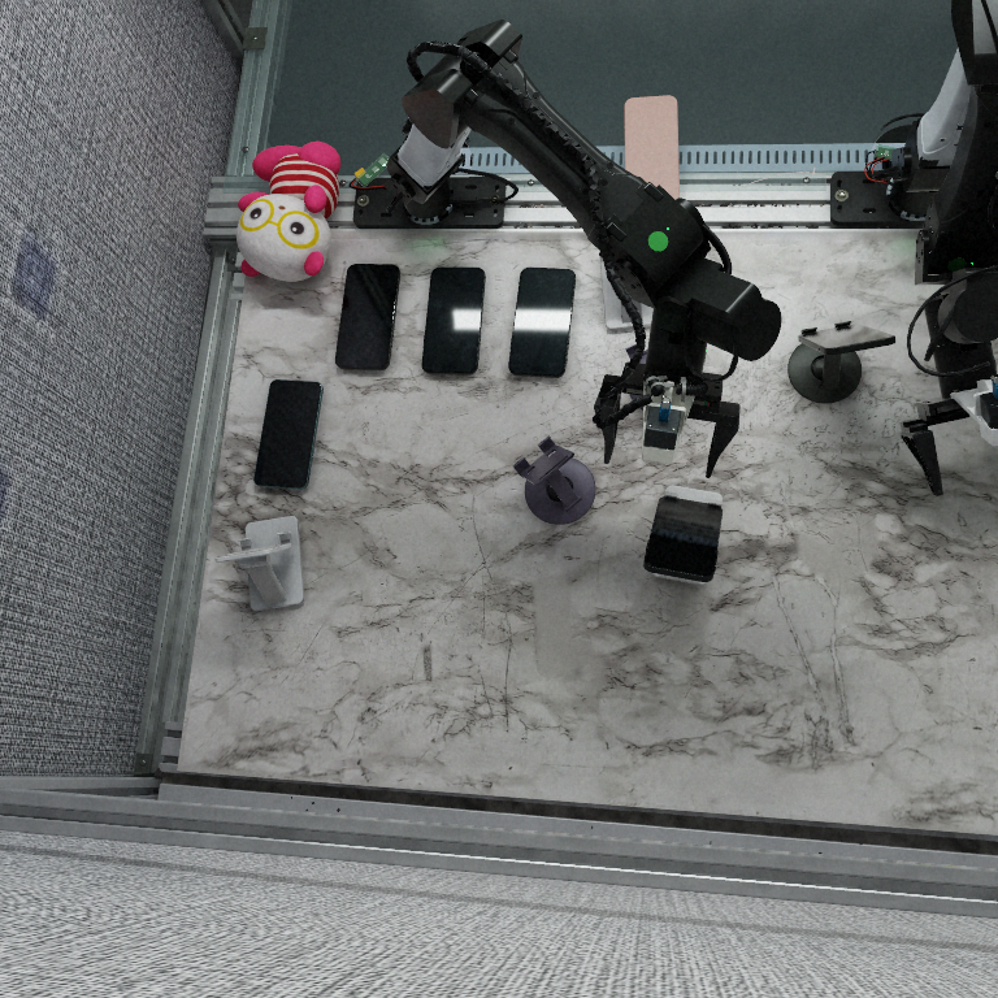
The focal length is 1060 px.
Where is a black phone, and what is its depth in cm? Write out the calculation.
Pixel: (669, 539)
Opposite edges: (651, 533), (718, 545)
Size in pixels = sqrt((718 - 651)**2 + (545 - 533)**2) = 68 px
Real size ~ 7.0 cm
Depth = focal length * real size / size in pixels = 1060 * 7.0 / 68 = 109.1 cm
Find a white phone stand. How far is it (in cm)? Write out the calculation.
Pixel: (261, 558)
Opposite edges: (253, 522), (267, 609)
Size in pixels = sqrt((267 - 253)**2 + (609 - 522)**2) = 88 px
Real size ~ 11.0 cm
Depth = focal length * real size / size in pixels = 1060 * 11.0 / 88 = 132.5 cm
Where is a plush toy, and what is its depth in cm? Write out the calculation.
Pixel: (293, 246)
Opposite edges: (238, 202), (331, 215)
Size in pixels = sqrt((331 - 238)**2 + (215 - 202)**2) = 94 px
Real size ~ 12.6 cm
Depth = focal length * real size / size in pixels = 1060 * 12.6 / 94 = 142.1 cm
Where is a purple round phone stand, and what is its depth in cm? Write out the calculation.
Pixel: (571, 480)
Opposite edges: (535, 460), (581, 516)
Size in pixels = sqrt((581 - 535)**2 + (516 - 460)**2) = 72 px
Real size ~ 8.9 cm
Depth = focal length * real size / size in pixels = 1060 * 8.9 / 72 = 131.0 cm
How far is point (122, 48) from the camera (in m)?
1.222
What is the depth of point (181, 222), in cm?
138.5
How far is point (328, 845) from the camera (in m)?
0.738
